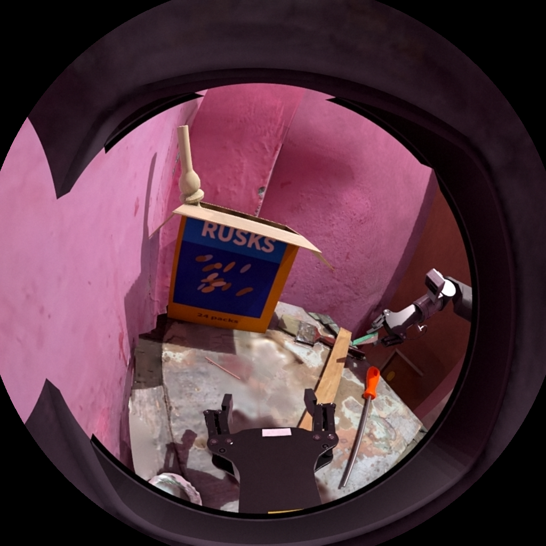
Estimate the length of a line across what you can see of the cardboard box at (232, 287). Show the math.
Actual size ≈ 24.7 cm
Edge pixels: (223, 327), (251, 215)
Apparent size = √((251 - 223)² + (327 - 215)²) = 115 px
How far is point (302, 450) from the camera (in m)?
0.093
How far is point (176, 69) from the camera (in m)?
0.009
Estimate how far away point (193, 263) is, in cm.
33.8
